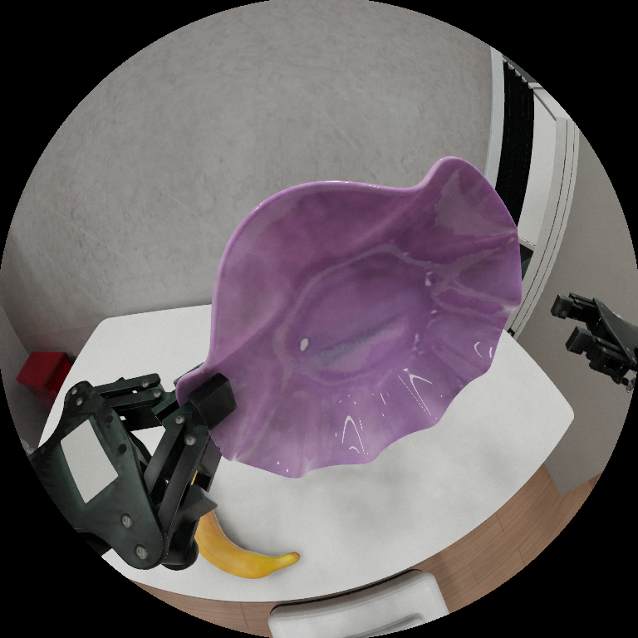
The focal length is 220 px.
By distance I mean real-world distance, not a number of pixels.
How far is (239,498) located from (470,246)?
33.7 centimetres

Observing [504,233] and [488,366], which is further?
[488,366]

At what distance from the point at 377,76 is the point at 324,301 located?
0.574 m

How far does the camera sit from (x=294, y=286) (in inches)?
4.33

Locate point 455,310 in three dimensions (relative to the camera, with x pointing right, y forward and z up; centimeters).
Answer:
(10.9, 15.4, 0.7)

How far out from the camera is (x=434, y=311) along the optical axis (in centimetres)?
16.4

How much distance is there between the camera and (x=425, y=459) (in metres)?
0.248

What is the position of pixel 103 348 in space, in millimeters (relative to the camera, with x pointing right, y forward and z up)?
(-536, 364, -73)

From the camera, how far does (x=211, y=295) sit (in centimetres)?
52.6

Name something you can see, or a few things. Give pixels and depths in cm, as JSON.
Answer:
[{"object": "yellow banana", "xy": [213, 532], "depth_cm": 13.8}]

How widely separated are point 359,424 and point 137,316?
0.627 m

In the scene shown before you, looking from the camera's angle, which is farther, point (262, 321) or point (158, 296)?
point (158, 296)

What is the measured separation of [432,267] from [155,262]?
579 mm

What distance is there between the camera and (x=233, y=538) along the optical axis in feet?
0.506

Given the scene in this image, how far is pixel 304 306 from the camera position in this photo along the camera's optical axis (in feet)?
0.417

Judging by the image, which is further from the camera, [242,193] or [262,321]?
[242,193]

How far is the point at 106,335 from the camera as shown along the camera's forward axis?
0.402 metres

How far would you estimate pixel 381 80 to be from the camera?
0.919ft
